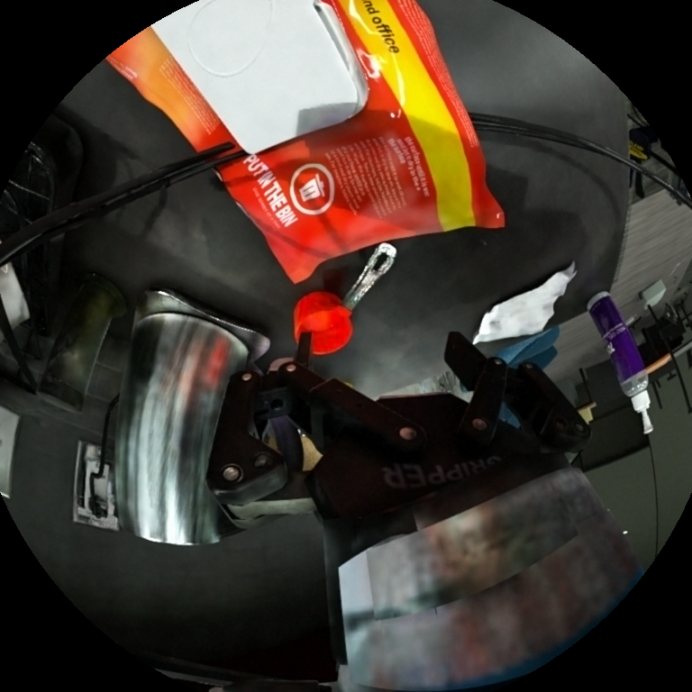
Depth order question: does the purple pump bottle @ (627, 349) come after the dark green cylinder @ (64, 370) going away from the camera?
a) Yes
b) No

a) Yes

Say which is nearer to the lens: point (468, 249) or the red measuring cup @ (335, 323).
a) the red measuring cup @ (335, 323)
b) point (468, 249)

b) point (468, 249)

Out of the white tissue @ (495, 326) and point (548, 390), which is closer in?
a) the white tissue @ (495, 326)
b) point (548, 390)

b) point (548, 390)

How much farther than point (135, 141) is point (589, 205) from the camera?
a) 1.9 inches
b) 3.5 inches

a) 1.9 inches

